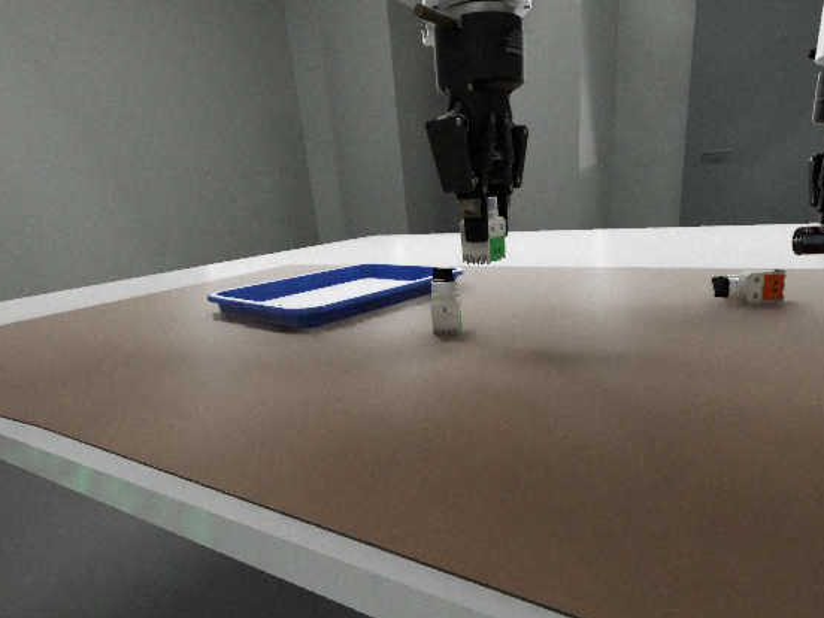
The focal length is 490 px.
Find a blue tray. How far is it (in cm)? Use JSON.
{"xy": [339, 288], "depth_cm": 85.6}
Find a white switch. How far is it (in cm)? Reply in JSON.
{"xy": [499, 230], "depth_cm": 45.7}
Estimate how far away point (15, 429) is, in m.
0.378
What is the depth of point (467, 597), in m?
0.191
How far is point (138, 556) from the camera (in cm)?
137.4
